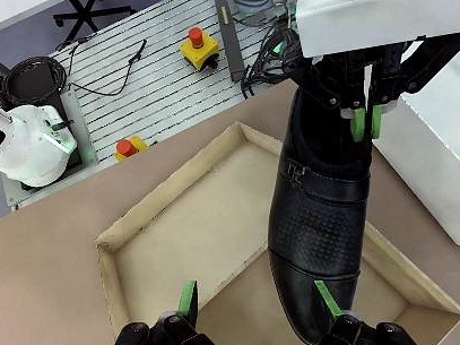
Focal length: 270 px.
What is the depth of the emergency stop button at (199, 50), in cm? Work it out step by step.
Physical span ≈ 10.2 cm
Opposite edges: (186, 39), (217, 65)
Span in the image = √((217 − 186)² + (65 − 39)²) = 40 px
Distance = focal length × physical span / span in the image = 270 × 10.2 / 40 = 68.8 cm
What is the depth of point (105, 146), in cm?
70.4
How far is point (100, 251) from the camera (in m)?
0.45
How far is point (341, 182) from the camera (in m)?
0.22
